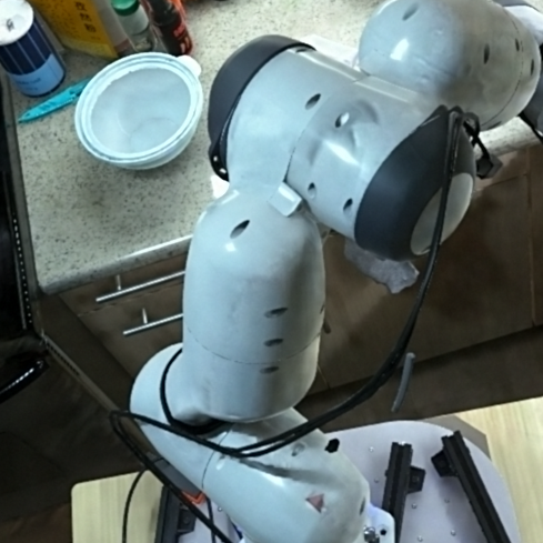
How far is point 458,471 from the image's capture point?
4.321ft

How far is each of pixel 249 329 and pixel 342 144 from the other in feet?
0.499

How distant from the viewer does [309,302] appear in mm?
816

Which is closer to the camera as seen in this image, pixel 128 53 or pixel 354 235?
pixel 354 235

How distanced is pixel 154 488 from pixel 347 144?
78.1 cm

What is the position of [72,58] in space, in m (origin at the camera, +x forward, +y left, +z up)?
(1.769, 0.318, 0.341)

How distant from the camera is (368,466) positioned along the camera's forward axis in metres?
1.369

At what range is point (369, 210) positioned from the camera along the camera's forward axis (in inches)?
29.82

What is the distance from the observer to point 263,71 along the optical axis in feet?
2.655

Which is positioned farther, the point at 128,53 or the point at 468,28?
the point at 128,53

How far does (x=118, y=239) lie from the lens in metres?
1.598

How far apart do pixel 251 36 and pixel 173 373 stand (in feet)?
2.882

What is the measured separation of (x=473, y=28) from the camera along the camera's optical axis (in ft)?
2.674

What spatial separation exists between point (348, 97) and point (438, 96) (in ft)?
0.235

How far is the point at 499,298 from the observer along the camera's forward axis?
6.715 ft

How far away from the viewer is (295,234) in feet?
2.590

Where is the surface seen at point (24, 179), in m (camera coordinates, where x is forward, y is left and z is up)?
(1.682, 0.374, 0.140)

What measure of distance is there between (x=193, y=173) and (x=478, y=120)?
0.843 m

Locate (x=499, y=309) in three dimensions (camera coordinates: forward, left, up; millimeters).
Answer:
(2089, -431, -71)

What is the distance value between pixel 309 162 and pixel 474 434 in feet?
2.254
